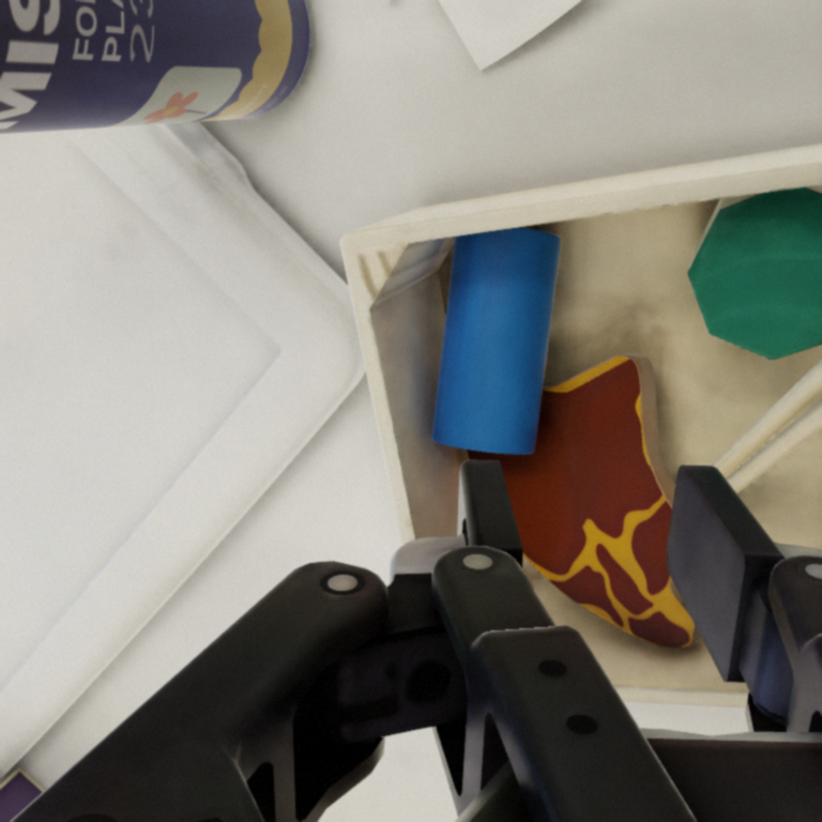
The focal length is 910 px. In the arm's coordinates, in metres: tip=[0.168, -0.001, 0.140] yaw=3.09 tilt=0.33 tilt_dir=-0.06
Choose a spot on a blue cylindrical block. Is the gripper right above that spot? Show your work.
Blue cylindrical block: at (507, 366)
Spot straight below the gripper: (637, 376)
Error right in the picture ≈ -0.033 m
Error up in the picture ≈ 0.002 m
Picture right, in the arm's axes = (cos(yaw), sin(yaw)) = (cos(3.09), sin(3.09)) = (-0.999, 0.052)
Picture up, in the arm's axes = (-sin(yaw), cos(yaw)) = (-0.052, -0.999)
Move = error right × picture right + error up × picture up = -0.033 × (-0.999, 0.052) + 0.002 × (-0.052, -0.999) = (0.033, -0.004) m
Goal = tip + move = (0.168, -0.001) + (0.033, -0.004) = (0.201, -0.005) m
Distance to move = √(0.033² + (-0.004)²) = 0.033 m
Lined up (within 0.02 m)? 0.033 ≥ 0.02, so no
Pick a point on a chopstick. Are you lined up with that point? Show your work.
Chopstick: at (777, 412)
Spot straight below the gripper: (637, 376)
Error right in the picture ≈ 0.035 m
Error up in the picture ≈ 0.002 m
Picture right, in the arm's axes = (cos(yaw), sin(yaw)) = (cos(3.09), sin(3.09)) = (-0.999, 0.052)
Picture up, in the arm's axes = (-sin(yaw), cos(yaw)) = (-0.052, -0.999)
Move = error right × picture right + error up × picture up = 0.035 × (-0.999, 0.052) + 0.002 × (-0.052, -0.999) = (-0.035, 0.000) m
Goal = tip + move = (0.168, -0.001) + (-0.035, 0.000) = (0.133, -0.001) m
Distance to move = √((-0.035)² + 0.000²) = 0.035 m
Lined up (within 0.02 m)? 0.035 ≥ 0.02, so no
